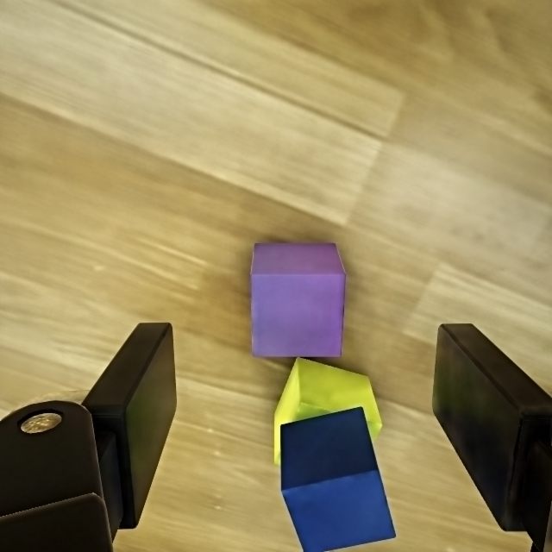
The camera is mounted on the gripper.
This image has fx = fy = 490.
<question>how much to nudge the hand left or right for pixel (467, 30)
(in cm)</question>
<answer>4.4 centimeters to the right.</answer>
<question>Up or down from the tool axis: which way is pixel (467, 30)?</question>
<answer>Up.</answer>
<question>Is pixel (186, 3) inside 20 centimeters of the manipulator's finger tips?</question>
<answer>Yes.</answer>
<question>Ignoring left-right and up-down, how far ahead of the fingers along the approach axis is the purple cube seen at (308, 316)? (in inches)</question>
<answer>0.8 inches.</answer>
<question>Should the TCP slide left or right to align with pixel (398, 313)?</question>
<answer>Right.</answer>
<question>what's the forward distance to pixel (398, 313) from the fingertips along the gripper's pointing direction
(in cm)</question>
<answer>4.9 centimeters.</answer>
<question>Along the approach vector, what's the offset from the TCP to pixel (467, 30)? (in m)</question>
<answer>0.038 meters.</answer>
